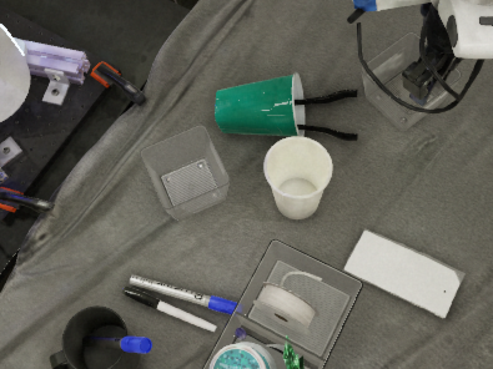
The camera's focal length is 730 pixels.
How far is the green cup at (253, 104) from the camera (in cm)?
110.4
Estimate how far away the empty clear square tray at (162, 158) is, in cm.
106.3
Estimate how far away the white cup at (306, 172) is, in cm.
95.5
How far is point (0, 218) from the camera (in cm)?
108.2
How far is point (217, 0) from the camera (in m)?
1.204
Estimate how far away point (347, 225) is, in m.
1.009
